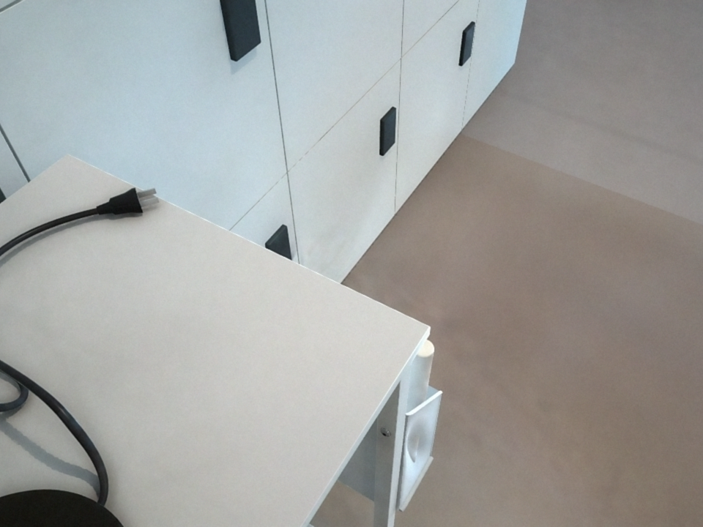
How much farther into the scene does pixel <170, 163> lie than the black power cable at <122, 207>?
21.8cm
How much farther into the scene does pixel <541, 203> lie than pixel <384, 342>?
114.1cm
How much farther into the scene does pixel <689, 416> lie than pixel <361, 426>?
80.2cm
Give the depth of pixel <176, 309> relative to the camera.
54.1cm
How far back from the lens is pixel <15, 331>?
53.1cm
